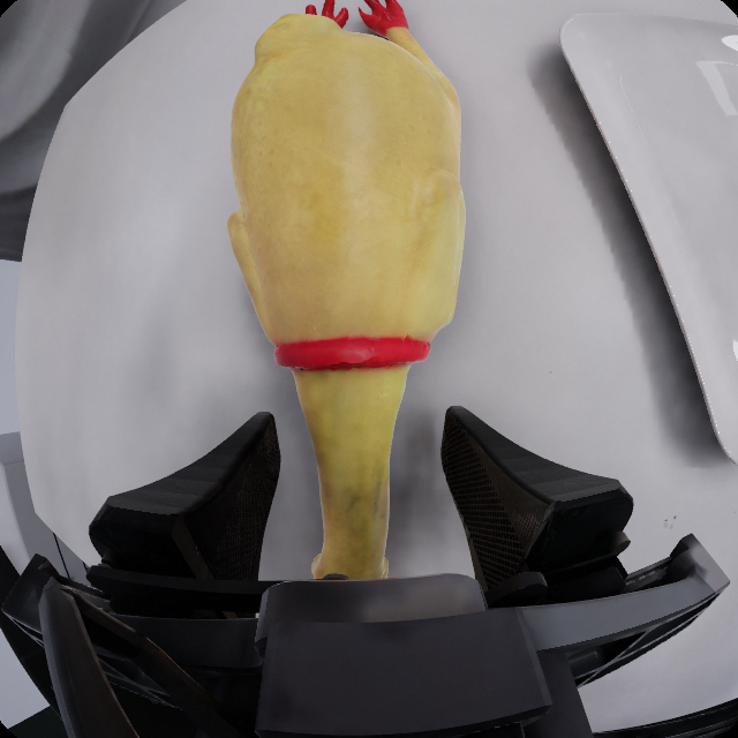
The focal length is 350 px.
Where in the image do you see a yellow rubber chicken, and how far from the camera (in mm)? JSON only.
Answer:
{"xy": [334, 202], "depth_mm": 82}

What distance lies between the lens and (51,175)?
298mm

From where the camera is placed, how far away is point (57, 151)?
0.982ft

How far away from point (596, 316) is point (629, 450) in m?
0.058

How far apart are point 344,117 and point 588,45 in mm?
143

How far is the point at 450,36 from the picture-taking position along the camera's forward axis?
0.130m

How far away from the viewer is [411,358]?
10.2 centimetres

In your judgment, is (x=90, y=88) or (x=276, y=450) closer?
(x=276, y=450)

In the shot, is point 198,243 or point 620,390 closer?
point 620,390

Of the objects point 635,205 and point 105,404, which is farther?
point 105,404

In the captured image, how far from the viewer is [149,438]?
0.677ft

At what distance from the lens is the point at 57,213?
0.902 ft

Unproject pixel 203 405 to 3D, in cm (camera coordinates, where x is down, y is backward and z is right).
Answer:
(2.1, -18.6, -9.5)

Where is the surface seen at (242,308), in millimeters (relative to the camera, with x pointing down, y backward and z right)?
(-32, -174, -66)

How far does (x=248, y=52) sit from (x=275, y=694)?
314mm

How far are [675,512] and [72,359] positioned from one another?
449mm

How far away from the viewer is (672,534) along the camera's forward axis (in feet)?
0.351

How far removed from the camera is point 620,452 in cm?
11.8
